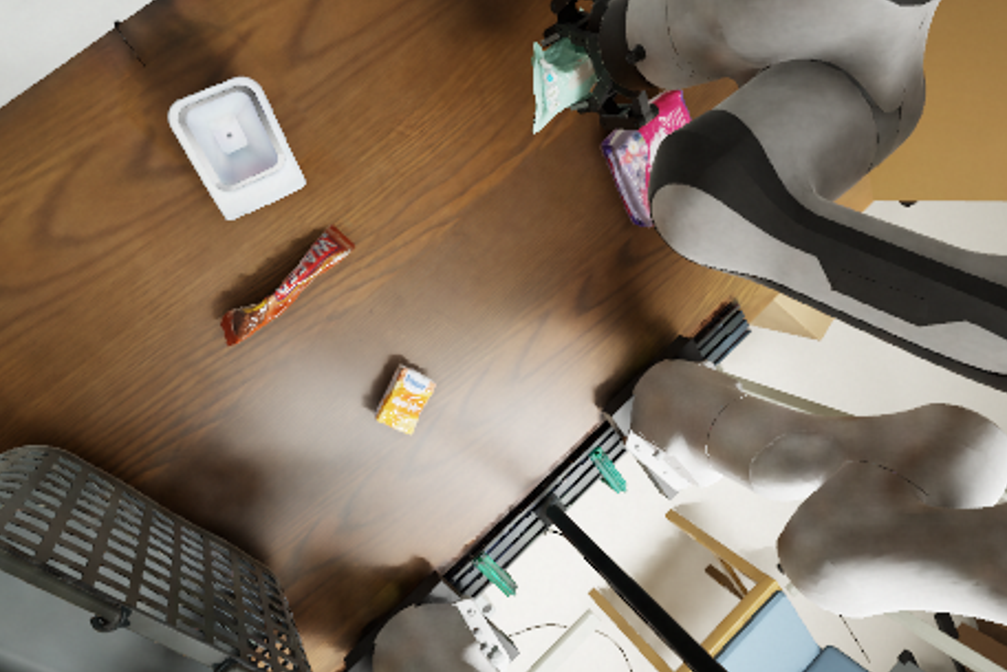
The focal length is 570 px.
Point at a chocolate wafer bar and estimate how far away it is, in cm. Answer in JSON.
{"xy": [278, 300], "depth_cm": 62.1}
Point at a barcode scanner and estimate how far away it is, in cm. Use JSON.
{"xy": [263, 159], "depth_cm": 56.8}
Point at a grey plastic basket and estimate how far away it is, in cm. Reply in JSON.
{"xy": [65, 613], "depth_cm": 62.6}
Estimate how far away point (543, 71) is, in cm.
54.0
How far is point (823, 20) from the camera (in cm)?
29.9
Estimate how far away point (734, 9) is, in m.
0.329
